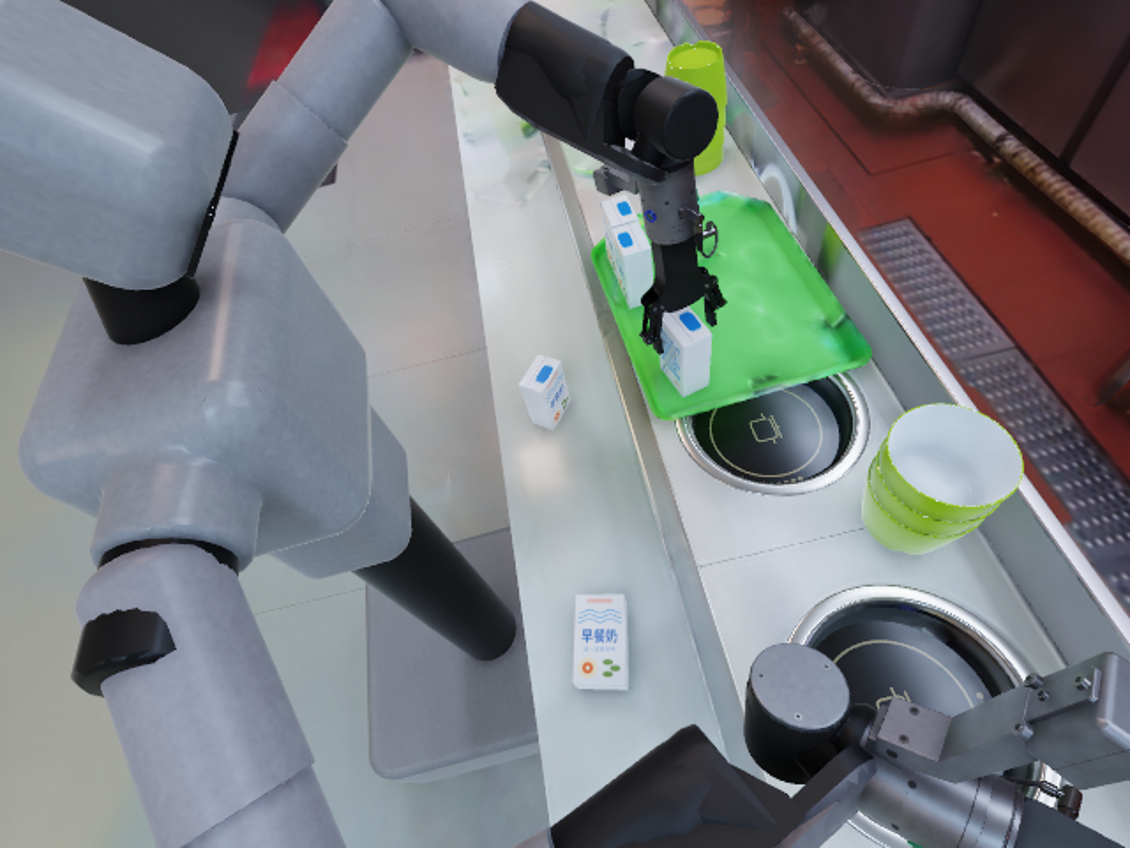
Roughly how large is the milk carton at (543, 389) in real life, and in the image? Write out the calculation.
Actual size ≈ 12.0 cm
Endpoints: (535, 356), (553, 429)
Size in the image = √((553 - 535)² + (429 - 356)²) = 75 px
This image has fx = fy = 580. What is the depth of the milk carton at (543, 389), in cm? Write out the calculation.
Distance = focal length · actual size / size in the image = 580 · 12.0 / 75 = 92.8 cm
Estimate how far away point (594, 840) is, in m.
0.34
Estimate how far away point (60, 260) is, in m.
0.36
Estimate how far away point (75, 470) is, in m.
0.41
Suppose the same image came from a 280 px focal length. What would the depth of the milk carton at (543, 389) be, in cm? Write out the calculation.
Distance = focal length · actual size / size in the image = 280 · 12.0 / 75 = 44.8 cm
